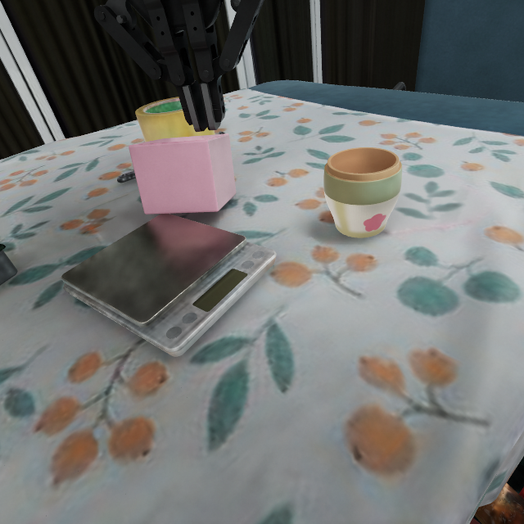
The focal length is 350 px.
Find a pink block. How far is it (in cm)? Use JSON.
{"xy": [179, 175], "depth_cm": 29.2}
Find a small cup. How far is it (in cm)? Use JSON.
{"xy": [358, 184], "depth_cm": 23.8}
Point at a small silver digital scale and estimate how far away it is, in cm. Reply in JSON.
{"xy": [169, 297], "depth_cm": 21.8}
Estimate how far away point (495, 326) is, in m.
0.190
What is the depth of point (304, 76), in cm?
123.7
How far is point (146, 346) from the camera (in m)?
0.211
